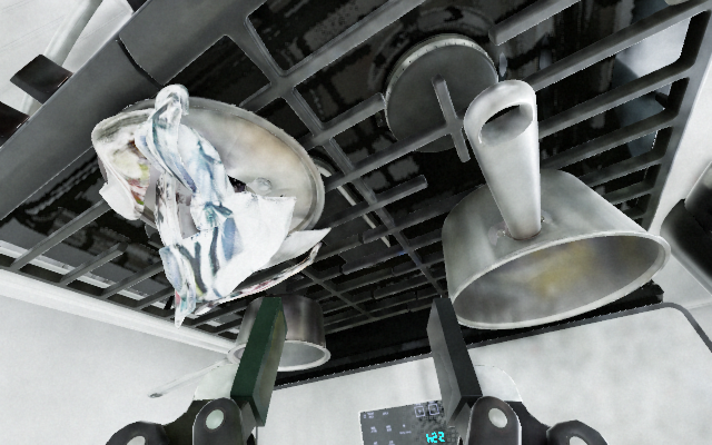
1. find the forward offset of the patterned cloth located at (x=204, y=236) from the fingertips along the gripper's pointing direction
8.0 centimetres
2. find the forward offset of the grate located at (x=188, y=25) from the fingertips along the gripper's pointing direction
13.4 centimetres
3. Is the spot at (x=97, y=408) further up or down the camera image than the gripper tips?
down
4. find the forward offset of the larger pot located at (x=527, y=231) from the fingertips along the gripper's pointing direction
9.1 centimetres
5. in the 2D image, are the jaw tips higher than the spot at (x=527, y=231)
no
